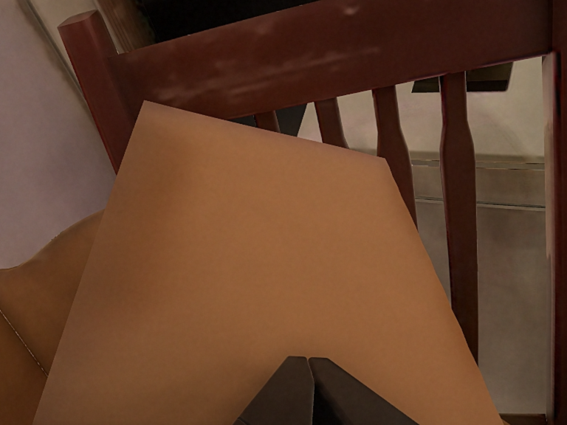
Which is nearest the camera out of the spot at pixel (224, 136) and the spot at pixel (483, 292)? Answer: spot at pixel (224, 136)
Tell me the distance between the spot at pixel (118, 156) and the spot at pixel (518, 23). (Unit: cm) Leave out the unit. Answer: 33.2
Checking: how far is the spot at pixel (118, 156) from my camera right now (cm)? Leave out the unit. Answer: 45.2
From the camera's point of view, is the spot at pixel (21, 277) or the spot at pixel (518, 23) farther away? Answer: spot at pixel (518, 23)
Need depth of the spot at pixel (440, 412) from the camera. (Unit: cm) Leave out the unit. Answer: 12.9
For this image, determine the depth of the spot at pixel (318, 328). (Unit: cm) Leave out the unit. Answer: 13.2
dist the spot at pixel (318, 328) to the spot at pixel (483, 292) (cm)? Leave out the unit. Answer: 57.7
